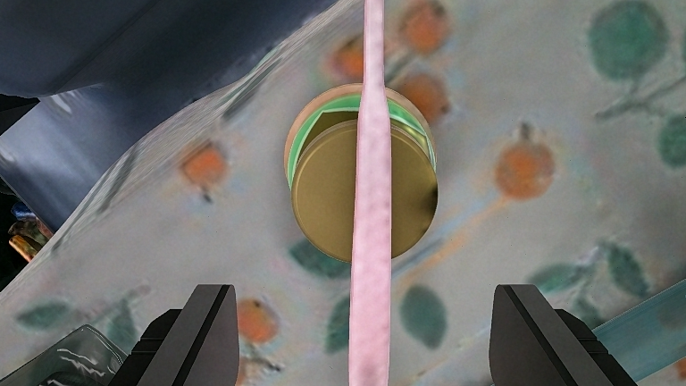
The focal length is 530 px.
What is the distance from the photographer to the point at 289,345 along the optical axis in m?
0.249

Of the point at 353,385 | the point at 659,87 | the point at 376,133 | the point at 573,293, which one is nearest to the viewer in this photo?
the point at 376,133

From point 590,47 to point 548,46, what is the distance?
0.054 ft

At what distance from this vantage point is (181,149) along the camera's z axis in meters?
0.228

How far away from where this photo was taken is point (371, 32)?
0.150 m

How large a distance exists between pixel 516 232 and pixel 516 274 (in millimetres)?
20

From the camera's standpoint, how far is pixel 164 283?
23.9cm

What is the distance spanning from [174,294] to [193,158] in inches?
2.52

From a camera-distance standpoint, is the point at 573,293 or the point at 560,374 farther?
the point at 573,293

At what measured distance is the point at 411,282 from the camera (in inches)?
9.41

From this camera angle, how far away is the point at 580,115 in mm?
216

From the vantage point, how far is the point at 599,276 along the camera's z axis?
0.781 ft

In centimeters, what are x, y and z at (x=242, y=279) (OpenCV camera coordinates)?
(-4.5, 3.8, 23.9)

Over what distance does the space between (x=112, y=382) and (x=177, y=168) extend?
152mm

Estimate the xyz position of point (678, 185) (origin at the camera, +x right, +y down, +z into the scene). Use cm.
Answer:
(14.1, -0.3, 22.5)

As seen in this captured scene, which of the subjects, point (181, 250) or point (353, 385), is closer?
point (353, 385)

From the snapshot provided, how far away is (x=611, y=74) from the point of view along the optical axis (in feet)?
0.694
